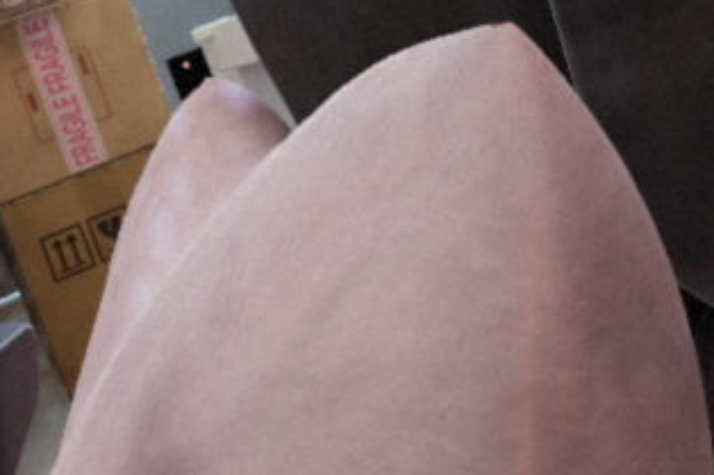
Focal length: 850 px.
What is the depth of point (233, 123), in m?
0.372
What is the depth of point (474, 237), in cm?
6.6
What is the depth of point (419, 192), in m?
0.070
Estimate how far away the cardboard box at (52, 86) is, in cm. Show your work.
Real size ~ 18.8 cm
Edge pixels: (25, 11), (84, 173)
Size in the image = sqrt((84 - 25)**2 + (173 - 11)**2) = 172 px
Distance = focal length * real size / size in the image = 850 * 18.8 / 172 = 92.9 cm
